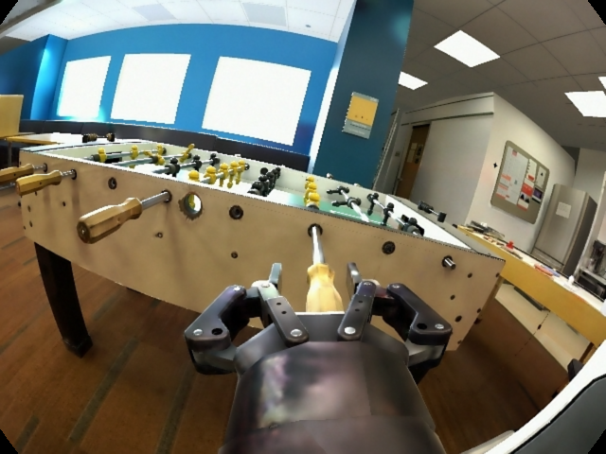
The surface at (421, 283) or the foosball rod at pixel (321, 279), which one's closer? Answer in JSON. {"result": "foosball rod at pixel (321, 279)"}
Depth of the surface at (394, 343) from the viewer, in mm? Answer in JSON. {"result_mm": 106}
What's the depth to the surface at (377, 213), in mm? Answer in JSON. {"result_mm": 1173}
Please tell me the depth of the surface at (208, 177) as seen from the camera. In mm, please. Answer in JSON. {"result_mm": 656}
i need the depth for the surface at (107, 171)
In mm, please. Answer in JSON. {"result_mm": 423}
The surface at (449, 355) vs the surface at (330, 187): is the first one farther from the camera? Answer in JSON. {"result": true}
